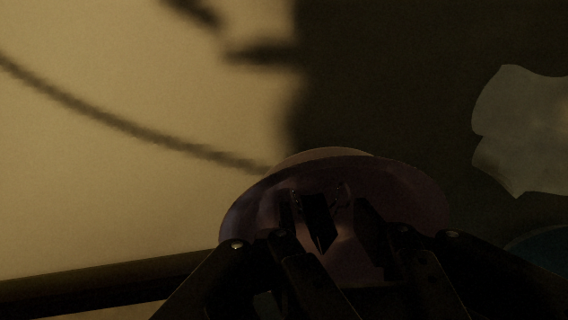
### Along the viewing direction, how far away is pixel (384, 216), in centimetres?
approx. 18.0 cm

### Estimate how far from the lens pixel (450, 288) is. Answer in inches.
approx. 3.2 in

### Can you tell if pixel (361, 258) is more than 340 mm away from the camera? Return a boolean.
false

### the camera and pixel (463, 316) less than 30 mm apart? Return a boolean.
false

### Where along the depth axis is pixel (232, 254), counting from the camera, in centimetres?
approx. 10.7 cm

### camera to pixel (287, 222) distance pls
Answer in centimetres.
approx. 13.6 cm

